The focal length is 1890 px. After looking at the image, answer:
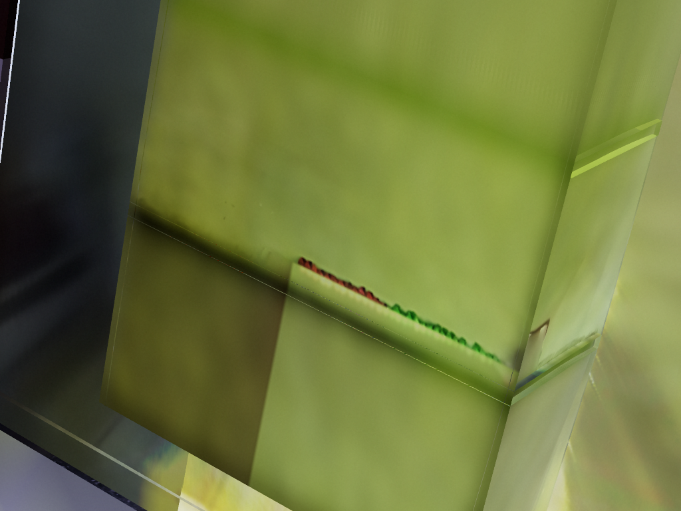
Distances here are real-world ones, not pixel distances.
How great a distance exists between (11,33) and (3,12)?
0.055m

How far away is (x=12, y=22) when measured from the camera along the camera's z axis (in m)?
4.393

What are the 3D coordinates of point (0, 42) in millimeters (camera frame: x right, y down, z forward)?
(-792, -496, 4406)

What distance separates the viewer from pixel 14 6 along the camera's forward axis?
172.24 inches

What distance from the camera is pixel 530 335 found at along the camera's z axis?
11.245 feet

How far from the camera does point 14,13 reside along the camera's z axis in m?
4.386

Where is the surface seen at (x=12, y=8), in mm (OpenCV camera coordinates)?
(-757, -570, 4374)

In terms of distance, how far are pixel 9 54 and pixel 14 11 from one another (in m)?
0.108

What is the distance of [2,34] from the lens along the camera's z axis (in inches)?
173.01

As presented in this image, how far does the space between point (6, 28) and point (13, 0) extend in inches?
2.73

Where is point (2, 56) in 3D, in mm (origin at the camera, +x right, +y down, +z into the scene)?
(-787, -465, 4413)

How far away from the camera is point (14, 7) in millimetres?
4376

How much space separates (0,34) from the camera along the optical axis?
439.8 centimetres

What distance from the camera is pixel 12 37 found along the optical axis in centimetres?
441.2
